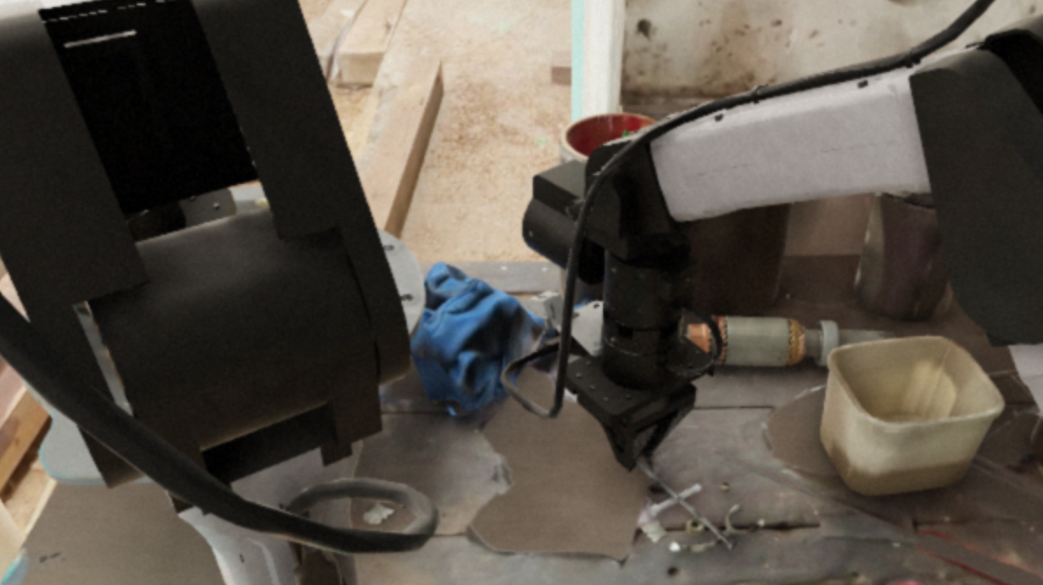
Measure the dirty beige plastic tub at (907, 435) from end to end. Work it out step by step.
Real size ≈ 13.9 cm
Edges: (822, 424), (1004, 404)
Size in the image = √((1004 - 822)² + (424 - 404)²) = 183 px
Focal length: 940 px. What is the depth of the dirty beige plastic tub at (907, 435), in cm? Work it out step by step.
Distance = focal length × real size / size in the image = 940 × 13.9 / 183 = 71.4 cm
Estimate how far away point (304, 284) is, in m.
0.259
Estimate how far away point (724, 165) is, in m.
0.512
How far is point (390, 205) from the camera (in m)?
2.351
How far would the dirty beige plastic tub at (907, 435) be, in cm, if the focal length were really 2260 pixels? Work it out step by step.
Distance = focal length × real size / size in the image = 2260 × 13.9 / 183 = 171.7 cm
